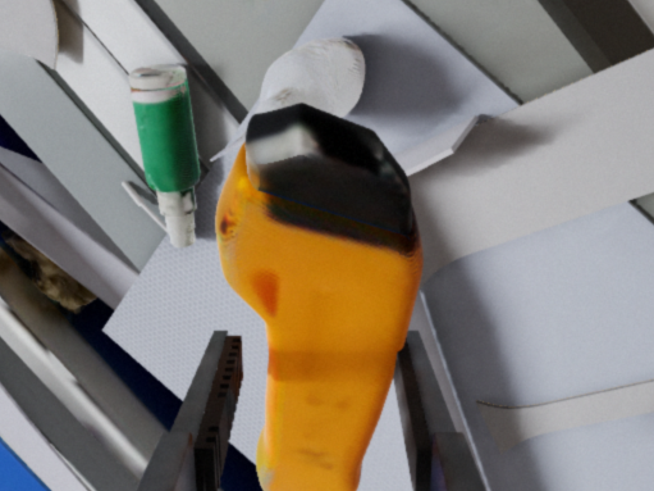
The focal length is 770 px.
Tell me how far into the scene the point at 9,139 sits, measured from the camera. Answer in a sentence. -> The point at 9,139 appears at a camera distance of 63.4cm.
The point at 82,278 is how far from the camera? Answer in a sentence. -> Looking through the camera, the point at 82,278 is about 61.9cm away.
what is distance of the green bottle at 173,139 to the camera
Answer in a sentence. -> Relative to the camera, the green bottle at 173,139 sits at a depth of 41.0cm.
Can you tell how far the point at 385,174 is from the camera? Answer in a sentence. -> From the viewpoint of this photo, the point at 385,174 is 15.2cm away.
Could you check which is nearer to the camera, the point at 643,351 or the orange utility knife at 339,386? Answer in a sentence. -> When the point at 643,351 and the orange utility knife at 339,386 are compared by distance to the camera, the closer is the orange utility knife at 339,386.
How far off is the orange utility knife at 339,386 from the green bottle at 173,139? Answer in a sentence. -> The distance from the green bottle at 173,139 to the orange utility knife at 339,386 is 24.6cm.
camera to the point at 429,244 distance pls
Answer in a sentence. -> The point at 429,244 is at a depth of 40.1cm.
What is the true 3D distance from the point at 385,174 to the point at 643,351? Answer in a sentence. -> The 3D distance between the point at 385,174 and the point at 643,351 comes to 28.3cm.
